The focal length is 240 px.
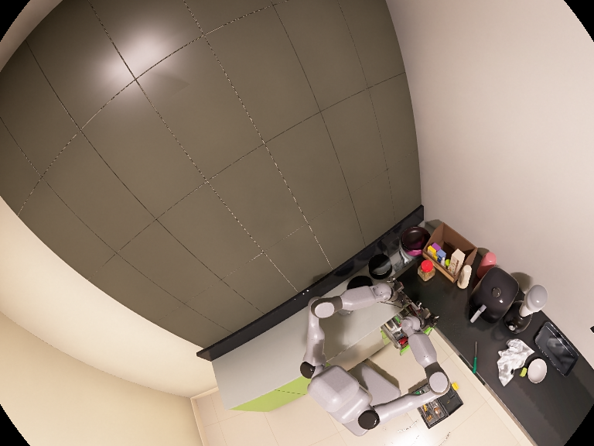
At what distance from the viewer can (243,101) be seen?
86.2 centimetres

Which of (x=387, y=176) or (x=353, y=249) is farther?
(x=353, y=249)

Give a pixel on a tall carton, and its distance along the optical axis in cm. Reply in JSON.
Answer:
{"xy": [458, 255], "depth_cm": 118.4}

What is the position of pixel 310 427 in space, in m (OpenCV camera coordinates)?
(0.125, 1.889, 1.645)

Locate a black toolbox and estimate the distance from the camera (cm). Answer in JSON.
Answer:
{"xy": [453, 403], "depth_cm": 128.6}

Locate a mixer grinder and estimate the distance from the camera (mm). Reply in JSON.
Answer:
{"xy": [518, 309], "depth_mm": 879}

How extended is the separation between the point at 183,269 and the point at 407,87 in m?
1.60

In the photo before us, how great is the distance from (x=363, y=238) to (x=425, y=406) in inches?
60.20

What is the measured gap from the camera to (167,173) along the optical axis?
885 millimetres

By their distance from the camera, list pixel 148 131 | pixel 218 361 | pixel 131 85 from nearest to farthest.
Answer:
pixel 131 85, pixel 148 131, pixel 218 361

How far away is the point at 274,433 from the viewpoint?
5.555 ft

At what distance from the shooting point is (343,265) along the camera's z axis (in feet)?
5.58

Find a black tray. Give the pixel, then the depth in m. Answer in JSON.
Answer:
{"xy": [544, 333], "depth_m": 0.771}

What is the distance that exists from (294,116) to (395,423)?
2.37 metres

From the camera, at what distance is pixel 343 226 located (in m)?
1.50

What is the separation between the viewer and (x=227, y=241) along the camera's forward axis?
119.6cm

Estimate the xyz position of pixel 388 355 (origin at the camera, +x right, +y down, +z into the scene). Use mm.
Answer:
(849, 1229, 1875)

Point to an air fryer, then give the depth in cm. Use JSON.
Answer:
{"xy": [499, 283], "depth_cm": 93.9}

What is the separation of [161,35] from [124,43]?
0.14 metres

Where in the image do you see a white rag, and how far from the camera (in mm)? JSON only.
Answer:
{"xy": [507, 368], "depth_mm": 786}

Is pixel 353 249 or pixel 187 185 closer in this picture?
pixel 187 185

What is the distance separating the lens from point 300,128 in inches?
40.46

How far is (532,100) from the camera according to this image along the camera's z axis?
1.655 feet
